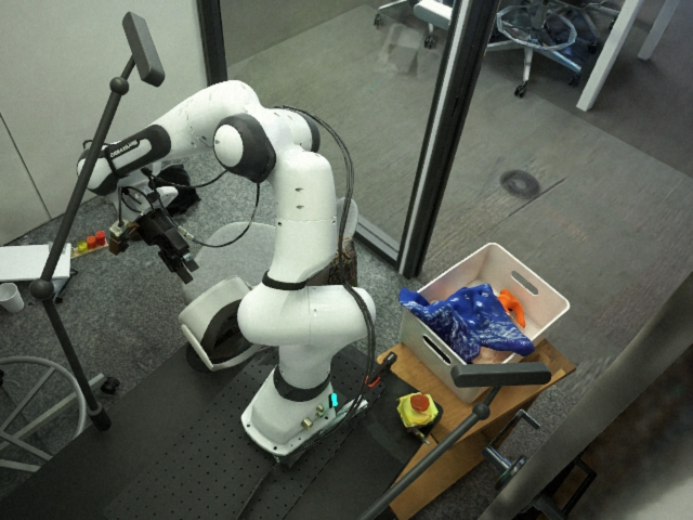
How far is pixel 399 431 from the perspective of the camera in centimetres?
137.0

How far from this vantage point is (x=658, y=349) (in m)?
0.620

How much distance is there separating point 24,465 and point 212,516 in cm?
106.0

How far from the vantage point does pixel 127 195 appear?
1.288 meters

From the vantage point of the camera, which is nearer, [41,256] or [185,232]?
[185,232]

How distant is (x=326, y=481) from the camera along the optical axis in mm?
1285

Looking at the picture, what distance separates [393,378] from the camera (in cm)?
145.6

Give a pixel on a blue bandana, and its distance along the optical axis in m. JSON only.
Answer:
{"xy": [479, 308], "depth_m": 1.527}

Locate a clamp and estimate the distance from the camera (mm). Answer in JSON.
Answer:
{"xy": [381, 368], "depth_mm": 1429}

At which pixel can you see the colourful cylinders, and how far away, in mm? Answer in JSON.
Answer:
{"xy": [81, 246], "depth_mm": 2586}

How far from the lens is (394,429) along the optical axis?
4.504 ft

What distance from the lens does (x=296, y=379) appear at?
46.79 inches

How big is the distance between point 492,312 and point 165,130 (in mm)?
927

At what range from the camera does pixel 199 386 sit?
4.604 feet

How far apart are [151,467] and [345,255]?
73.0 centimetres

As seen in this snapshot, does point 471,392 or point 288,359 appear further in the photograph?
point 471,392

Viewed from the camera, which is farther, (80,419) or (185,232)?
(80,419)

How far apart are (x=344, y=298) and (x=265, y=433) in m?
0.406

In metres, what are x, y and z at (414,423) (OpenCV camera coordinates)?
(0.153, 0.369, 1.321)

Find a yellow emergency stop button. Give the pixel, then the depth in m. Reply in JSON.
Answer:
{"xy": [415, 417], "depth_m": 1.321}

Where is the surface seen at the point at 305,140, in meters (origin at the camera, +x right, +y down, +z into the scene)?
(-0.073, -0.216, 1.054)
